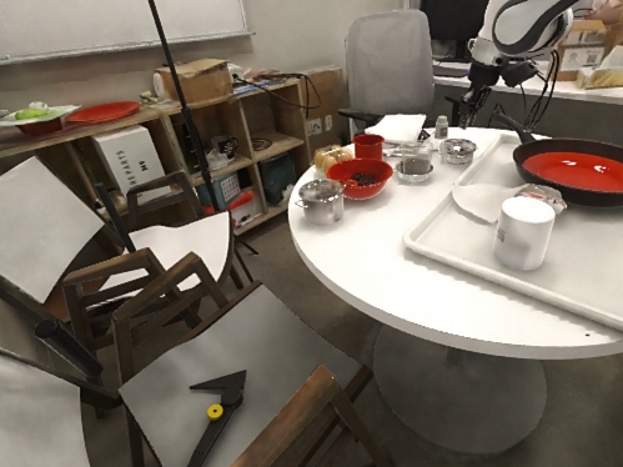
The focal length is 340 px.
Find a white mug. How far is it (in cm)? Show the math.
Pixel: (527, 245)
Edge pixels: (513, 268), (531, 198)
Size in pixels = √((531 - 513)² + (268 - 198)²) = 72 px
True size ≈ 12.3 cm
Depth = focal length × true size / size in pixels = 340 × 12.3 / 72 = 58.1 cm
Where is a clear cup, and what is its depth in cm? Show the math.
Pixel: (417, 157)
Edge pixels: (402, 160), (446, 148)
Size in pixels = √((446 - 402)² + (160 - 148)²) = 46 px
True size ≈ 12.0 cm
Depth = focal length × true size / size in pixels = 340 × 12.0 / 46 = 88.7 cm
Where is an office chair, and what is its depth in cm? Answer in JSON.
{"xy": [378, 64], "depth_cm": 183.1}
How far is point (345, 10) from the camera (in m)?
2.268
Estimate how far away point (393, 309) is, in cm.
51.9
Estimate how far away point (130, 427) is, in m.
0.835
